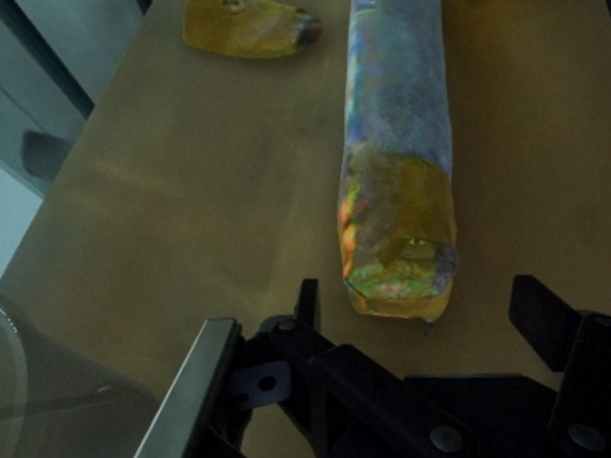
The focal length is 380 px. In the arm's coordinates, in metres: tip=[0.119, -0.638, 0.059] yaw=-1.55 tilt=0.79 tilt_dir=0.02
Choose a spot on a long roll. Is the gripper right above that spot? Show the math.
Long roll: pixel (383, 45)
Spot straight below the gripper: (392, 325)
Error right in the picture ~ 0.001 m
Error up in the picture ~ 0.183 m
Picture right, in the arm's axes = (cos(yaw), sin(yaw)) = (cos(-1.55), sin(-1.55)) = (0.021, -1.000)
Picture up, in the arm's axes = (-sin(yaw), cos(yaw)) = (1.000, 0.021)
Move = error right * picture right + error up * picture up = 0.001 * (0.021, -1.000) + 0.183 * (1.000, 0.021) = (0.183, 0.003) m
New position = tip + move = (0.119, -0.638) + (0.183, 0.003) = (0.302, -0.635) m
Distance to move = sqrt(0.183**2 + 0.003**2) = 0.183 m
Lined up (within 0.02 m)? 0.183 >= 0.02, so no
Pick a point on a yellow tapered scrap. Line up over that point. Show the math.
Yellow tapered scrap: pixel (217, 11)
Spot straight below the gripper: (392, 325)
Error right in the picture ~ -0.141 m
Error up in the picture ~ 0.282 m
Picture right, in the arm's axes = (cos(yaw), sin(yaw)) = (cos(-1.55), sin(-1.55)) = (0.021, -1.000)
Picture up, in the arm's axes = (-sin(yaw), cos(yaw)) = (1.000, 0.021)
Move = error right * picture right + error up * picture up = -0.141 * (0.021, -1.000) + 0.282 * (1.000, 0.021) = (0.279, 0.147) m
New position = tip + move = (0.119, -0.638) + (0.279, 0.147) = (0.398, -0.491) m
Distance to move = sqrt(0.279**2 + 0.147**2) = 0.315 m
Lined up already (within 0.02 m)? 0.315 >= 0.02, so no
